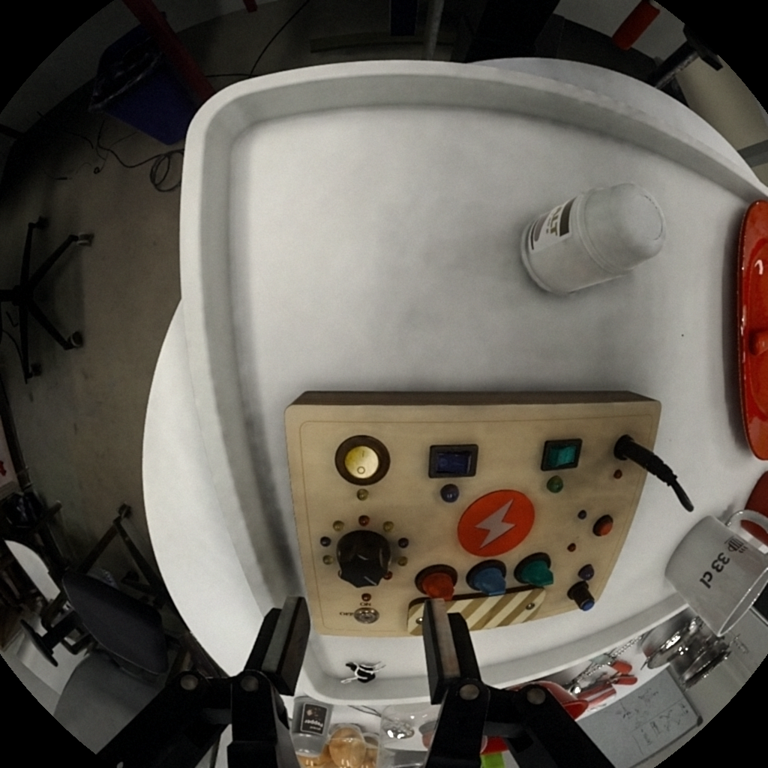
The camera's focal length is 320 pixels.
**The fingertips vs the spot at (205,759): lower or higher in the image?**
higher

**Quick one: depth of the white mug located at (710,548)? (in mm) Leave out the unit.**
151

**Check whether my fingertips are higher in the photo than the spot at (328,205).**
no

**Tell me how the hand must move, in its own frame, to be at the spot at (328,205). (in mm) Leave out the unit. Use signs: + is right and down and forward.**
-20, -167, 68

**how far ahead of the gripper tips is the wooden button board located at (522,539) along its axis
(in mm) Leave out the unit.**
37

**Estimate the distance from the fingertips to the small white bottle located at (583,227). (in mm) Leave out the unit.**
168

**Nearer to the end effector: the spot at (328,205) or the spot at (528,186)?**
spot at (328,205)

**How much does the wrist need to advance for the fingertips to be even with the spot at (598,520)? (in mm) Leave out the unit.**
38

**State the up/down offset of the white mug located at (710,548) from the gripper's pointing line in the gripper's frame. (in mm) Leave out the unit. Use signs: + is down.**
63

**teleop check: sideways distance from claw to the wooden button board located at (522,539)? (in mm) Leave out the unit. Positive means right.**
77

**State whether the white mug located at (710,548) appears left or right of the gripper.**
right

